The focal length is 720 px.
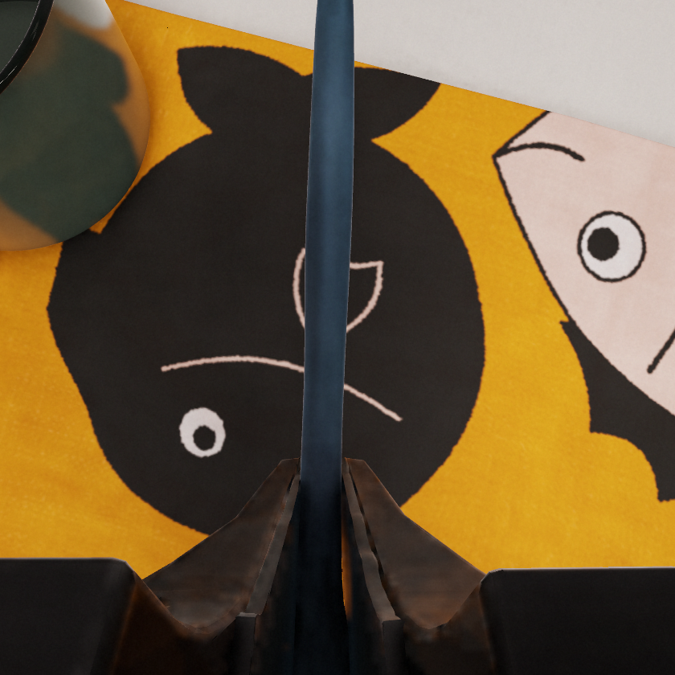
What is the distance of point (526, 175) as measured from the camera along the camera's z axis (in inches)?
9.41

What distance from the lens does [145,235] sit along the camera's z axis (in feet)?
0.774

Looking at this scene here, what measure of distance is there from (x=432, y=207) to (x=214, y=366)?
8.8cm

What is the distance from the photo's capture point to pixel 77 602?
0.112 ft

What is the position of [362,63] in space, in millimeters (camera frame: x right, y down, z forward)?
(8, -92, 244)

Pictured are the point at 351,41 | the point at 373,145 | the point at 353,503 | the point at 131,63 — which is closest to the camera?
the point at 353,503

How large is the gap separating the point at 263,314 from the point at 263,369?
1.8cm

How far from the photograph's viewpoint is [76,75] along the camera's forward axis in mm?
176

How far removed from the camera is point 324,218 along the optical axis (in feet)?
0.446

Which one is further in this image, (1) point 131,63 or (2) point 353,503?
(1) point 131,63

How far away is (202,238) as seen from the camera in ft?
0.774

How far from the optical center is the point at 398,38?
0.811ft

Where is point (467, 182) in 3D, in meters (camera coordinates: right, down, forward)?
(0.043, -0.051, 0.239)

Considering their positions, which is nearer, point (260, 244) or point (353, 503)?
point (353, 503)

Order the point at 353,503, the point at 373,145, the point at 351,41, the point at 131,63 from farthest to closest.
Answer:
the point at 373,145 > the point at 131,63 > the point at 351,41 > the point at 353,503

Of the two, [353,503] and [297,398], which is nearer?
[353,503]

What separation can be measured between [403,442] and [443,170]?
0.090 metres

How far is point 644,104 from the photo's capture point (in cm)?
24.5

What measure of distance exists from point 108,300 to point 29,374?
3.3 cm

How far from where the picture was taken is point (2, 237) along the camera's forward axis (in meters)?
0.215

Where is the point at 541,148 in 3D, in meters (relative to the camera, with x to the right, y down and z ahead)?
(0.068, -0.063, 0.240)

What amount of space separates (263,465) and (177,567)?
141 mm

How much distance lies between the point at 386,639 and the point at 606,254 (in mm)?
198
